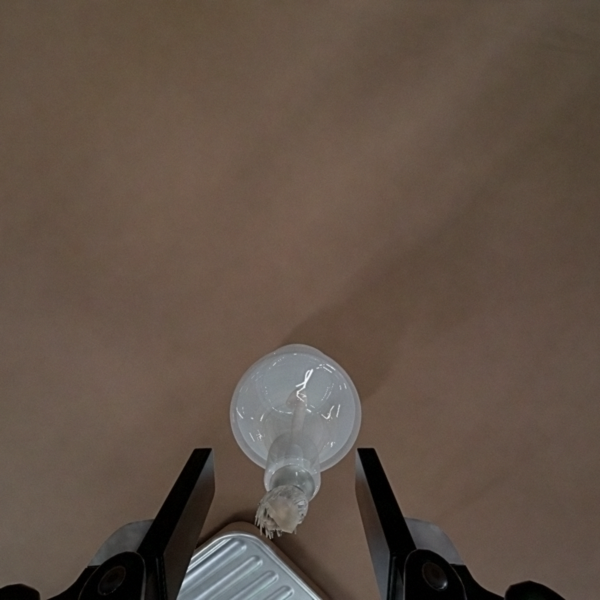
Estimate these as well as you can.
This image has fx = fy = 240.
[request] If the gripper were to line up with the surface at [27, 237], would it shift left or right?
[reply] Left
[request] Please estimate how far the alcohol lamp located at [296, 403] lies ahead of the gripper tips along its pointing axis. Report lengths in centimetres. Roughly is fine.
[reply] 2 centimetres
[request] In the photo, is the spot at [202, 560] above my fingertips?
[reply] No
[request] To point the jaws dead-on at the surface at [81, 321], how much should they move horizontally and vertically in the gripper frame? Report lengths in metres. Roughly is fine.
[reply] Left 0.16 metres, up 0.04 metres
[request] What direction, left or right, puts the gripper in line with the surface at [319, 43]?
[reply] Right
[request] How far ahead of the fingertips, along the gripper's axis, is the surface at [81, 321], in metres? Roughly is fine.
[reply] 0.09 metres
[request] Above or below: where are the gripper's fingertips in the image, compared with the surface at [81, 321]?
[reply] Below
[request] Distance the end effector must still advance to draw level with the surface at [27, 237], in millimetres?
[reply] 88 millimetres
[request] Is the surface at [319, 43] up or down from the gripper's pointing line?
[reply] Up
